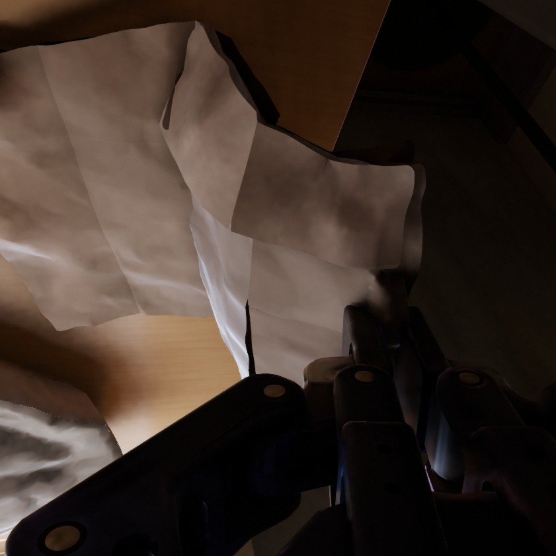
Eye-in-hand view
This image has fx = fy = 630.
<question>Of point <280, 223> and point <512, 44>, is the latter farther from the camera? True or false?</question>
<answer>True</answer>
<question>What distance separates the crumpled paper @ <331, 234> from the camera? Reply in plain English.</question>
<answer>Depth: 5.8 inches.</answer>
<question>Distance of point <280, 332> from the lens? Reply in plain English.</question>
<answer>7.2 inches from the camera.</answer>
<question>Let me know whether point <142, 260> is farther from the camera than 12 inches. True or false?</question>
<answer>False</answer>
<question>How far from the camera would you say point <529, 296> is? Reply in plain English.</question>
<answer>35.5 inches from the camera.</answer>
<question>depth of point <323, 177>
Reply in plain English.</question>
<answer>It's 5.9 inches away.</answer>
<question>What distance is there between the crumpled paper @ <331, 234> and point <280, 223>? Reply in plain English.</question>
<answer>0.5 inches or so.</answer>
